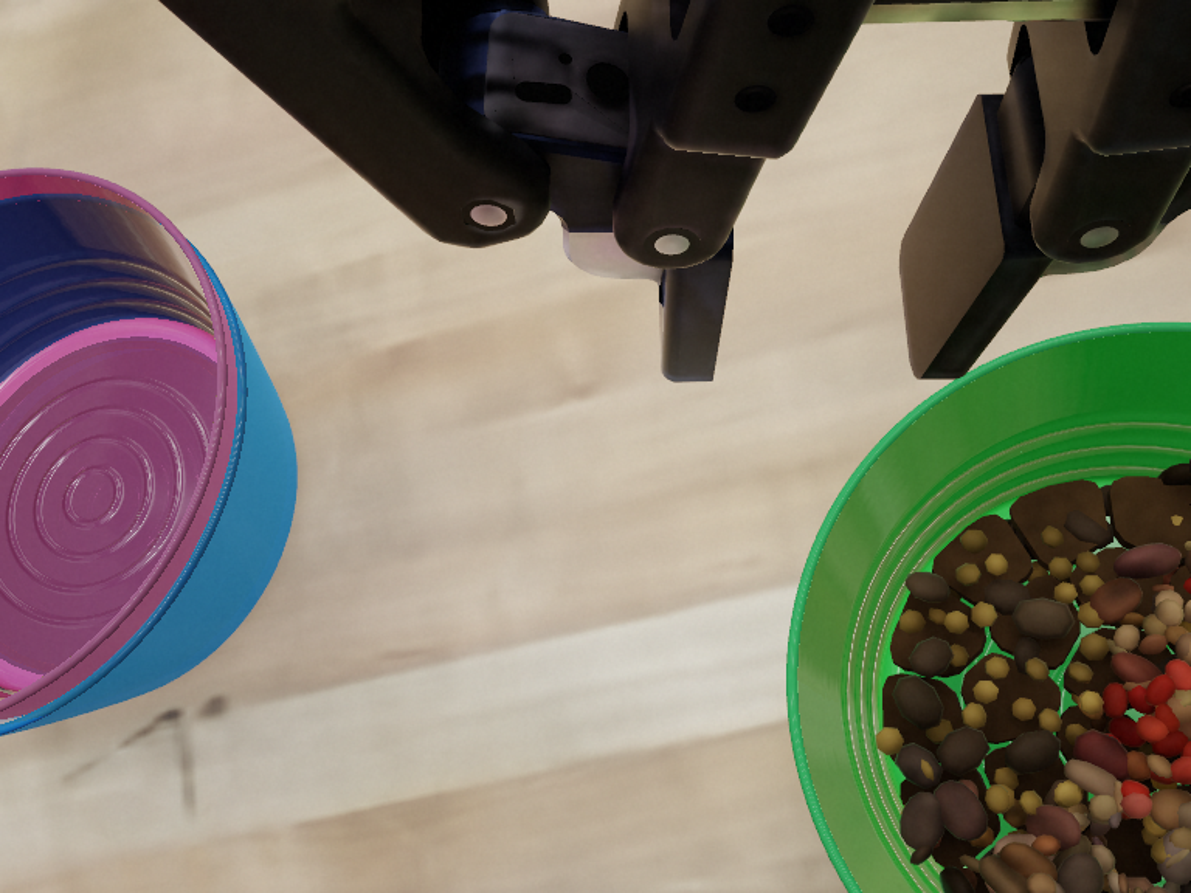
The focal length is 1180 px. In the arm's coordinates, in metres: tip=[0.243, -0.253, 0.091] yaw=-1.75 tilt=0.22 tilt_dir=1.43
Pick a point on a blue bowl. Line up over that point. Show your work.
Blue bowl: at (224, 588)
Spot straight below the gripper: (831, 495)
Error right in the image ≈ -0.122 m
Error up in the image ≈ -0.019 m
Image right, in the arm's axes = (cos(yaw), sin(yaw)) = (cos(-1.75), sin(-1.75)) = (-0.178, -0.984)
Image up, in the arm's axes = (-sin(yaw), cos(yaw)) = (0.984, -0.178)
Move = error right × image right + error up × image up = -0.122 × (-0.178, -0.984) + (-0.019) × (0.984, -0.178) = (0.003, 0.123) m
New position = tip + move = (0.243, -0.253) + (0.003, 0.123) = (0.246, -0.130) m
Length of the move = √(0.003² + 0.123²) = 0.123 m
Lined up before the move (within 0.02 m)? 0.123 ≥ 0.02, so no
